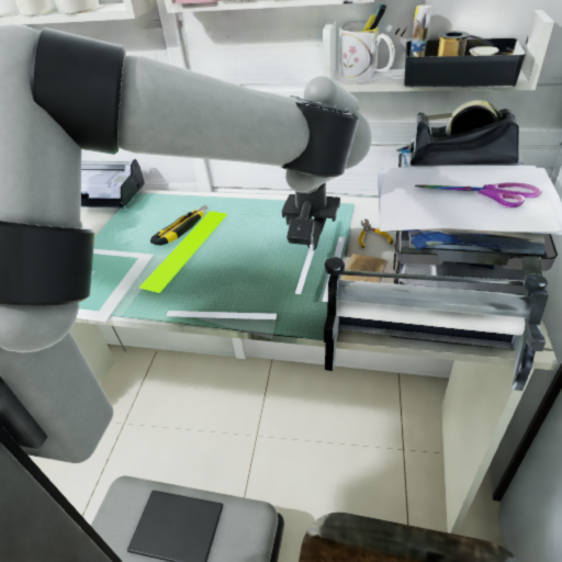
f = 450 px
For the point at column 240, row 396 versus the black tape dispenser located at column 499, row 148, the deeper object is the point at column 240, row 396.
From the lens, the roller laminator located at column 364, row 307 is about 72.3 cm away.
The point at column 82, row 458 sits 58.9 cm from the camera.
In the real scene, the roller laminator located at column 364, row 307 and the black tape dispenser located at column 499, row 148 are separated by 43.2 cm, point to point.
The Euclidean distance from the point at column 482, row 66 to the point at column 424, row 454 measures 110.7 cm.
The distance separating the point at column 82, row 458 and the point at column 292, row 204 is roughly 54.2 cm.
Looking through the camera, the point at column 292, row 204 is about 85.6 cm away.
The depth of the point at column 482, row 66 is 83.1 cm.
